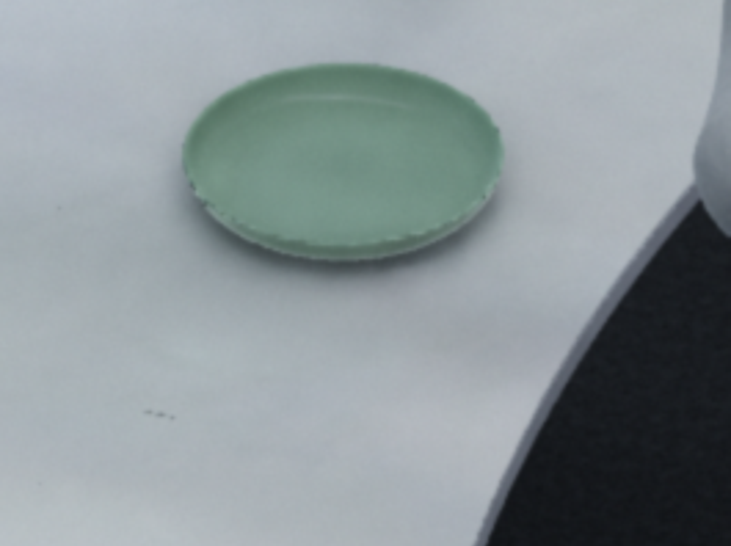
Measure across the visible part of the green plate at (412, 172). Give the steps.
Real size: about 20.1 cm
Edge pixels: (182, 161), (504, 161)
Size in pixels = 504 - 182 = 322 px
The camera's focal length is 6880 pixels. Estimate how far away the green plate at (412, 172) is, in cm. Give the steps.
Depth = focal length * real size / size in pixels = 6880 * 20.1 / 322 = 429.5 cm
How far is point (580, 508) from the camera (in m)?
5.262
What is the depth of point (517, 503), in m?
5.274
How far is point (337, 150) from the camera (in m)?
4.358
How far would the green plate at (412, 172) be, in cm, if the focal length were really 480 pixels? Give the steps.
Depth = focal length * real size / size in pixels = 480 * 20.1 / 322 = 30.0 cm
